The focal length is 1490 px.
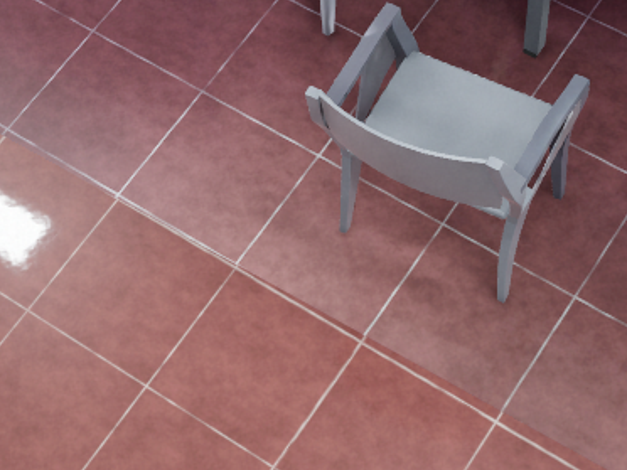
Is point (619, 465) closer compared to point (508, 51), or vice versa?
point (619, 465)

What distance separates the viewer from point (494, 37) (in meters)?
4.221

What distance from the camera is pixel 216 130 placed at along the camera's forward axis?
4132 millimetres

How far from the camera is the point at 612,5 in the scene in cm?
424.8

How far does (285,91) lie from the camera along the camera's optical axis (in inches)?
164.51

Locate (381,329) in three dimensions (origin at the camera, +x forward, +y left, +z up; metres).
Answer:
(3.814, -0.175, -0.242)

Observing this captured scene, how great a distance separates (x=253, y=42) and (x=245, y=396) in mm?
1089

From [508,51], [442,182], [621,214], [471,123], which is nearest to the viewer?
[442,182]

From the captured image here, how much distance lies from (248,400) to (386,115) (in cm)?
79.6

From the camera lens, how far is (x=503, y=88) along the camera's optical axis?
3630 millimetres

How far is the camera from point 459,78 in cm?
365.2

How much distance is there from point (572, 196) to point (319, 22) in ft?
2.958

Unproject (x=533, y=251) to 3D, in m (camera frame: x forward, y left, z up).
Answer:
(3.892, -0.575, -0.044)

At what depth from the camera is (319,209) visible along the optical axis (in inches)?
157.15

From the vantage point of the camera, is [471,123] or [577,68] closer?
[471,123]

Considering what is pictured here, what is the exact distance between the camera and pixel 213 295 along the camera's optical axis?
12.764 feet

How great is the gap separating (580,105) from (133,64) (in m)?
1.402
